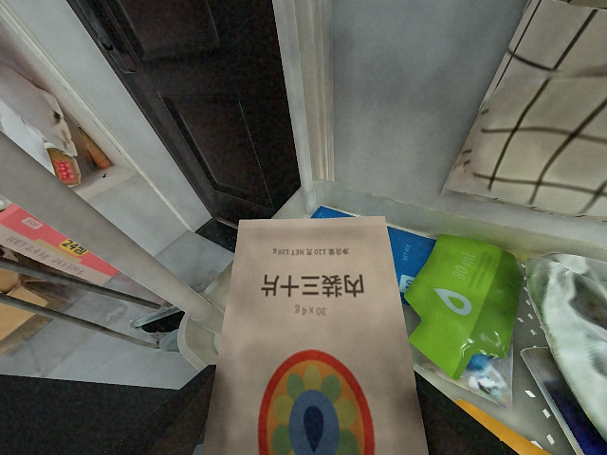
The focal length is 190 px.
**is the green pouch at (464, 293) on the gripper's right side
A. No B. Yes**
B.

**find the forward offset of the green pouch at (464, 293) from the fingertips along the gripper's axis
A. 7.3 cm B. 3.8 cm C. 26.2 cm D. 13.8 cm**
A.

